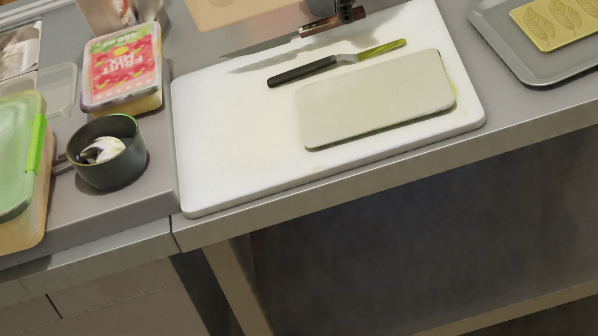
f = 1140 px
The segment joining the rounded rectangular slab located at column 394, row 79 and the offset spatula located at column 281, row 79 has a length of 0.17 m.
The actual distance between the knife located at column 333, row 23 and the fruit mix container located at column 135, row 58 is close to 0.29 m.
The fruit mix container located at column 135, row 58 is at a depth of 1.62 m.
